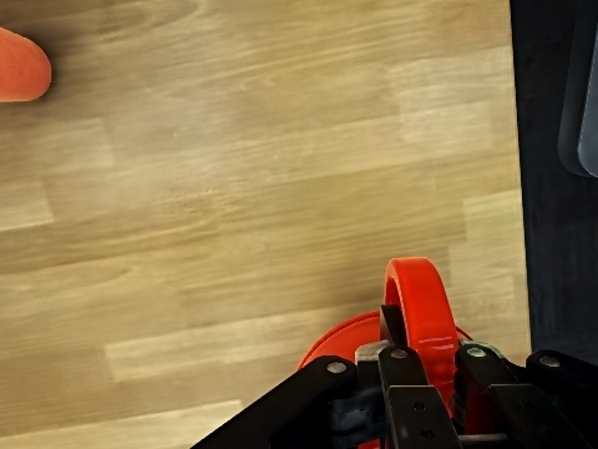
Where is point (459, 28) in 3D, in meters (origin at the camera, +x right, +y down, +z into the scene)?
(0.088, -0.107, 0.224)

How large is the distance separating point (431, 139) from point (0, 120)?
242 mm

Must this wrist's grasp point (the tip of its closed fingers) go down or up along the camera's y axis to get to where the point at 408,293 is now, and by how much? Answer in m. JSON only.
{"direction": "up", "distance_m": 0.019}

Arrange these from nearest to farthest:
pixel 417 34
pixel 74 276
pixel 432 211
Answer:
pixel 417 34 → pixel 432 211 → pixel 74 276

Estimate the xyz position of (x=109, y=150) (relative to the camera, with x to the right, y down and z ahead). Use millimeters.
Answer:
(-107, -42, 250)

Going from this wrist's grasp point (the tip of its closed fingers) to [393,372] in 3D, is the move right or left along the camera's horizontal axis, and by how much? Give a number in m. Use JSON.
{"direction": "left", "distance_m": 0.018}

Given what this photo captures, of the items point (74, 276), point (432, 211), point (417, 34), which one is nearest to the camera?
point (417, 34)

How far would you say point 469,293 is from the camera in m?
0.256

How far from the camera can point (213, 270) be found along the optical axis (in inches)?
10.33

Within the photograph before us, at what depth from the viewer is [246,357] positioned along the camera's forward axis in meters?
0.274

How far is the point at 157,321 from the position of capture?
0.272 meters

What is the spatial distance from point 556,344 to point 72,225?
1.158m

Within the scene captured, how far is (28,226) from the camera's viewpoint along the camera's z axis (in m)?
0.263

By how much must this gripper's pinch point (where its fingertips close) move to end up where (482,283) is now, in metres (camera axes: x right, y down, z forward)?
(0.072, -0.004, 0.091)

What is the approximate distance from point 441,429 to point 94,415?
0.909 feet

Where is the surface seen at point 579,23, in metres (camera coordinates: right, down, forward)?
(0.159, -0.114, 0.227)

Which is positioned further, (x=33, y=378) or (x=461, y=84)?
(x=33, y=378)

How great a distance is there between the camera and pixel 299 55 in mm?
232

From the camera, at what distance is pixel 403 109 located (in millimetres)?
235

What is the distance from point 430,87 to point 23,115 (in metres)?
0.228

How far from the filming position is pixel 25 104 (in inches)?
9.73

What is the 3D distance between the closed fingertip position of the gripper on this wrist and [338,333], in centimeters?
4.6

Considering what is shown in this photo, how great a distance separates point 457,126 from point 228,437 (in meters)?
0.206

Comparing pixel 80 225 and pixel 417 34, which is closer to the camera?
pixel 417 34

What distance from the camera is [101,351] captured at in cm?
27.8

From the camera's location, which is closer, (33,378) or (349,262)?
(349,262)

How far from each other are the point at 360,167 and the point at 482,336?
0.440 ft
